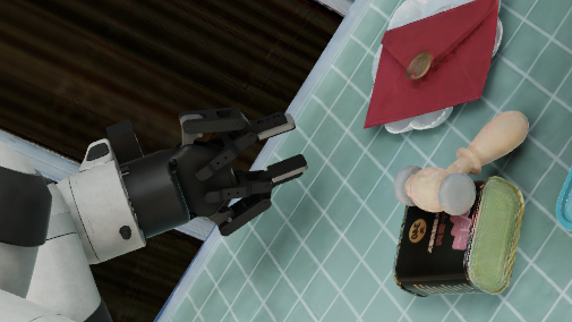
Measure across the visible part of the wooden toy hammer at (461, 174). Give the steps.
Physical span ≈ 11.6 cm
Opposite edges: (407, 205), (524, 140)
Apparent span = √((524 - 407)² + (205 - 140)²) = 134 px
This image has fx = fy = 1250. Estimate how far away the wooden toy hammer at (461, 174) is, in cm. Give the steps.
Distance from the camera = focal length · physical span / apparent span = 1250 · 11.6 / 134 = 108.2 cm
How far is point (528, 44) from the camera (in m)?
1.13
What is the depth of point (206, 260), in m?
1.45
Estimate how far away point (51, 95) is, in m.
1.88
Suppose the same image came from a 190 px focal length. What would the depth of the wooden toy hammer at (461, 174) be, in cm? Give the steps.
Distance from the camera = focal length · physical span / apparent span = 190 · 11.6 / 134 = 16.4 cm
